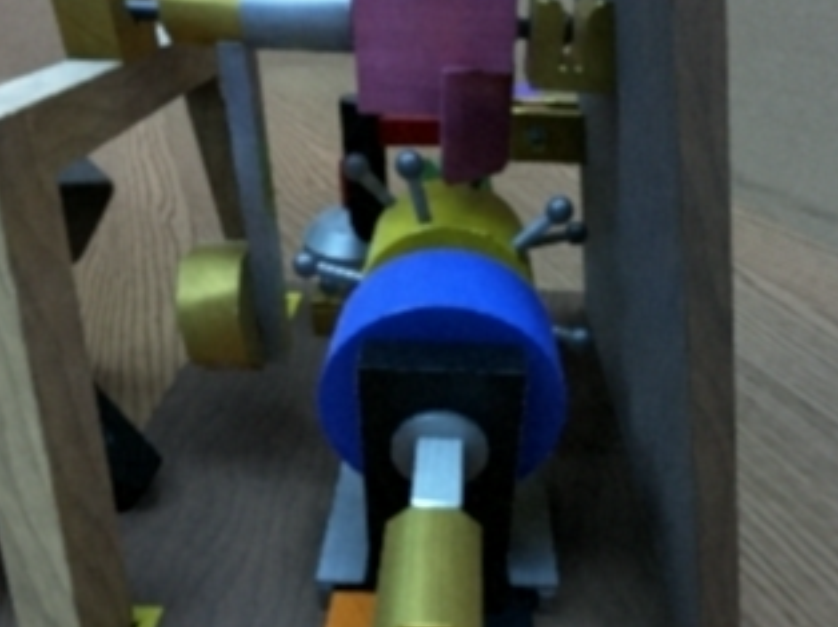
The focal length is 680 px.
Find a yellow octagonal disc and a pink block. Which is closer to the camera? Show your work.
Yellow octagonal disc: pixel (209, 302), depth ≈ 17.5 cm
Pink block: pixel (425, 62), depth ≈ 15.0 cm
Depths: 15.0 < 17.5
Answer: pink block
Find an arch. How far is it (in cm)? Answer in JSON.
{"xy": [105, 76], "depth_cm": 14.0}
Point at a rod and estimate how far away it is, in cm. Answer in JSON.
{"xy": [196, 4], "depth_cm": 14.4}
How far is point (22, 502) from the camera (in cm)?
12.6
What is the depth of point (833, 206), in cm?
42.5
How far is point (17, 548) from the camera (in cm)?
12.9
